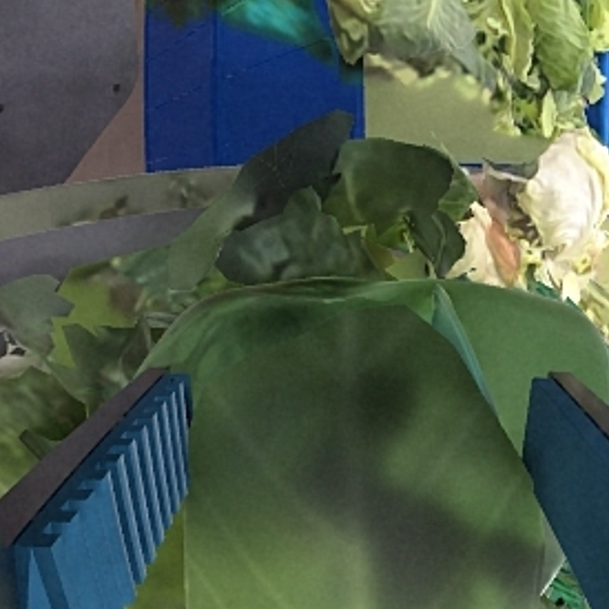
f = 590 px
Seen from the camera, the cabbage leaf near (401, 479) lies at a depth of 7.7 cm.
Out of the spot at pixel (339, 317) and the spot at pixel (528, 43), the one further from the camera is the spot at pixel (528, 43).
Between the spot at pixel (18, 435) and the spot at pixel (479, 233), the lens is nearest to the spot at pixel (18, 435).
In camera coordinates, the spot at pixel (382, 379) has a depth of 7.9 cm.
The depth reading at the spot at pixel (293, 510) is 7.9 cm.
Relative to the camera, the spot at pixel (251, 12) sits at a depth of 73.0 cm.
